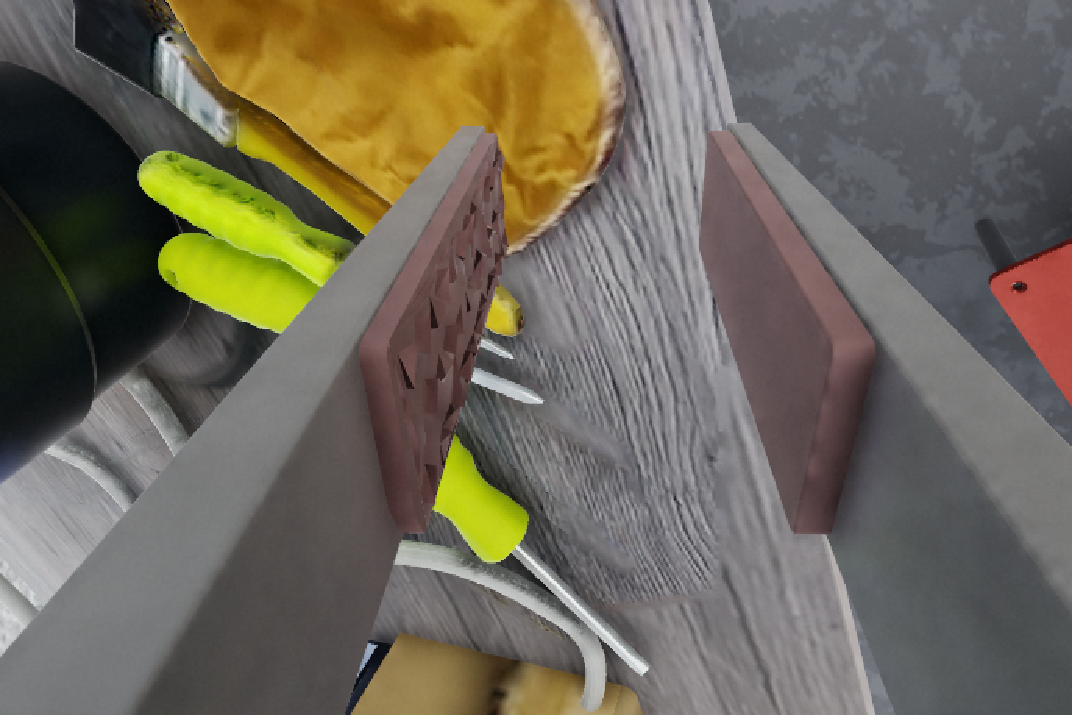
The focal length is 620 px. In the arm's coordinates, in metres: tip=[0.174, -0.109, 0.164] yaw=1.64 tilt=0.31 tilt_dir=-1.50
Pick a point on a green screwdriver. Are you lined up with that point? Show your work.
Green screwdriver: at (501, 515)
Where the gripper would land: (690, 91)
Gap right in the picture ≈ -0.058 m
Gap up in the picture ≈ -0.157 m
Picture right, in the arm's axes = (cos(yaw), sin(yaw)) = (cos(1.64), sin(1.64)) = (-0.069, 0.998)
Picture up, in the arm's axes = (-sin(yaw), cos(yaw)) = (-0.998, -0.069)
Move = gap right × picture right + gap up × picture up = -0.058 × (-0.069, 0.998) + (-0.157) × (-0.998, -0.069) = (0.161, -0.047) m
Target = tip + move = (0.174, -0.109) + (0.161, -0.047) = (0.335, -0.156) m
Distance to move = √(0.161² + (-0.047)²) = 0.168 m
Lined up (within 0.02 m)? 0.168 ≥ 0.02, so no
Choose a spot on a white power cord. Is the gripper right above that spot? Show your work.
White power cord: at (500, 575)
Where the gripper would land: (690, 91)
Gap right in the picture ≈ -0.063 m
Gap up in the picture ≈ -0.196 m
Picture right, in the arm's axes = (cos(yaw), sin(yaw)) = (cos(1.64), sin(1.64)) = (-0.069, 0.998)
Picture up, in the arm's axes = (-sin(yaw), cos(yaw)) = (-0.998, -0.069)
Move = gap right × picture right + gap up × picture up = -0.063 × (-0.069, 0.998) + (-0.196) × (-0.998, -0.069) = (0.200, -0.049) m
Target = tip + move = (0.174, -0.109) + (0.200, -0.049) = (0.374, -0.158) m
Distance to move = √(0.200² + (-0.049)²) = 0.206 m
Lined up (within 0.02 m)? 0.206 ≥ 0.02, so no
